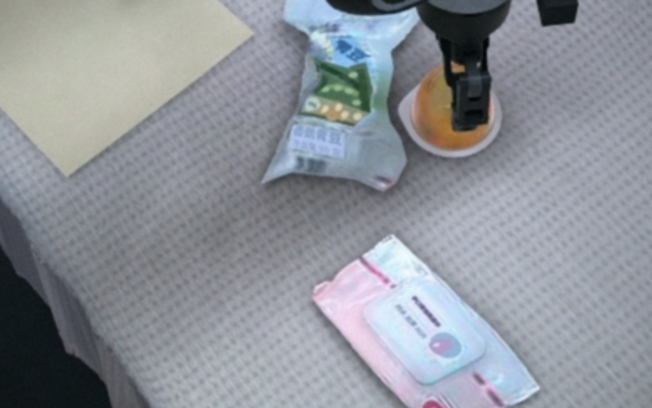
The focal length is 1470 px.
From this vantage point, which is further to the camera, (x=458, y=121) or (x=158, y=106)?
(x=158, y=106)

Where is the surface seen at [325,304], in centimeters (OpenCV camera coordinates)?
(-0.1, 8.3, 121.9)

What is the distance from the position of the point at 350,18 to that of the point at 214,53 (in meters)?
0.13

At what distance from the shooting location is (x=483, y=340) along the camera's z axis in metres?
1.18

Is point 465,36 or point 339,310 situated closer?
point 465,36

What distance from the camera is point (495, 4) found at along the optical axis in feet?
3.58

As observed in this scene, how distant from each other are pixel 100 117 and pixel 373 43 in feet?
0.83

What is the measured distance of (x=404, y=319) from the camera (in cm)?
119.4

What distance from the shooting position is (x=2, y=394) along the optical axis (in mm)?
1820

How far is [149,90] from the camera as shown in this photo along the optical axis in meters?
1.33

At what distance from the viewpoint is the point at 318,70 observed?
1.30m

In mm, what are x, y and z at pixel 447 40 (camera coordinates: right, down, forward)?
(96, -129, 1166)

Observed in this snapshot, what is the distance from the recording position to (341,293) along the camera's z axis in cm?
122.0

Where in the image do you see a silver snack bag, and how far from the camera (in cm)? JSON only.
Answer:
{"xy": [341, 72], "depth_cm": 129.8}

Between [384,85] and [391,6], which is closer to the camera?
[391,6]

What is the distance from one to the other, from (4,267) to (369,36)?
0.78 metres

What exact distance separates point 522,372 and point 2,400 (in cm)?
84.8

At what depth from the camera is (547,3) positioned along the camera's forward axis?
3.593ft
